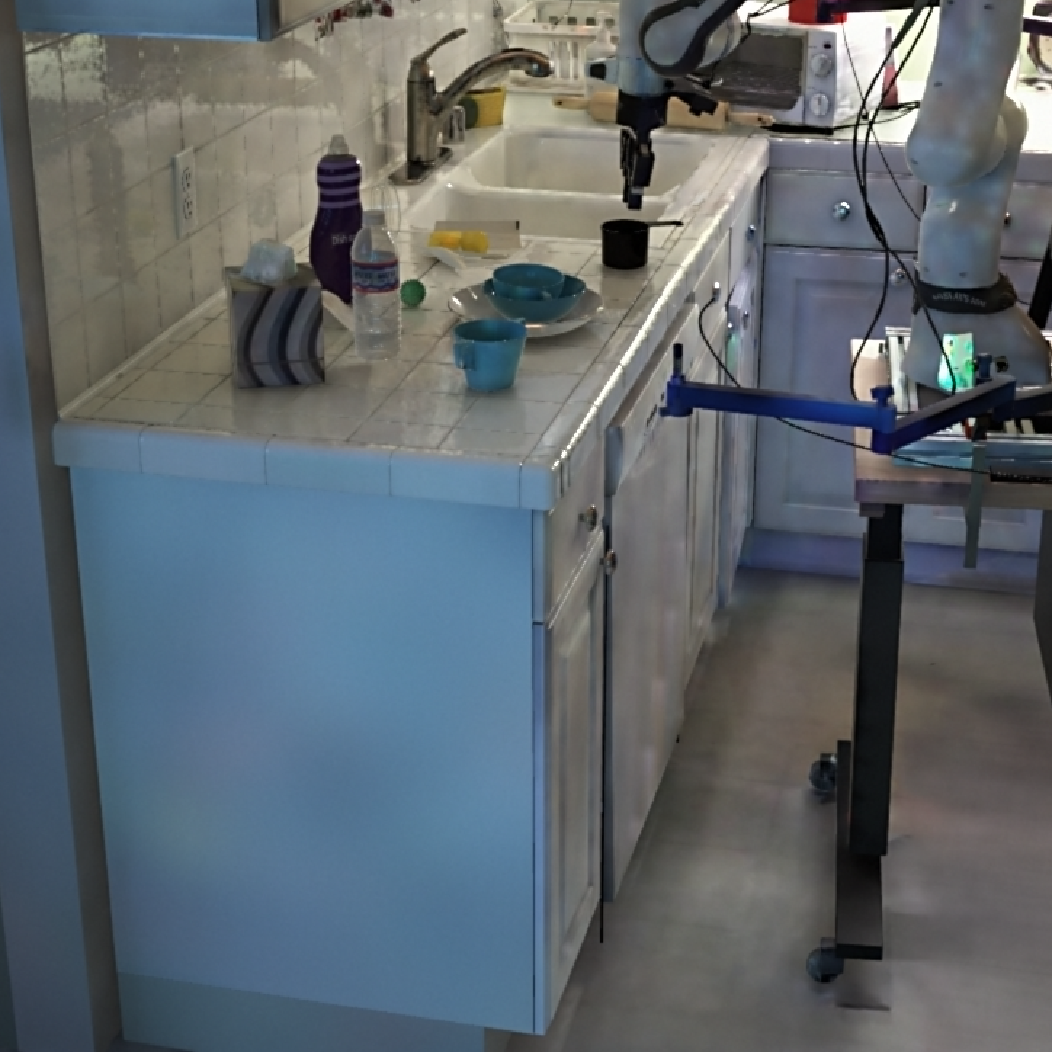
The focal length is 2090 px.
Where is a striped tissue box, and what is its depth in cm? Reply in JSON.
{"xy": [275, 292], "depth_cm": 262.3}
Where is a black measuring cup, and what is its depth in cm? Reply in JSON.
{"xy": [616, 241], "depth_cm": 313.9}
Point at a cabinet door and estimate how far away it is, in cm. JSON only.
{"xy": [580, 789], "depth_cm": 278.5}
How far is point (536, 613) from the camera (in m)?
2.50
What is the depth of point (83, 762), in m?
2.72
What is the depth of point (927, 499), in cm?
269.7
